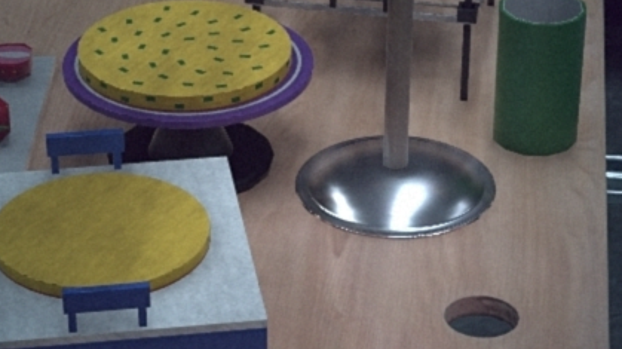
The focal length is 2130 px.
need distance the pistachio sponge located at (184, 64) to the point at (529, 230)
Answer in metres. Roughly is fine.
0.3 m
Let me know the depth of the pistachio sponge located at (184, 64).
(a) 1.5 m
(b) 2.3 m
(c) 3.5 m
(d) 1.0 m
a
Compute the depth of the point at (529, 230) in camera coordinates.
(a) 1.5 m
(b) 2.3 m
a
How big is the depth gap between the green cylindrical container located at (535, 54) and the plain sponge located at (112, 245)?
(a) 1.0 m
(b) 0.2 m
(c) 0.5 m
b
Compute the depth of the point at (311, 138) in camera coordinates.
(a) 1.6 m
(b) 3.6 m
a
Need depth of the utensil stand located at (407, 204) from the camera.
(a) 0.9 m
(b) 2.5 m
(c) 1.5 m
c
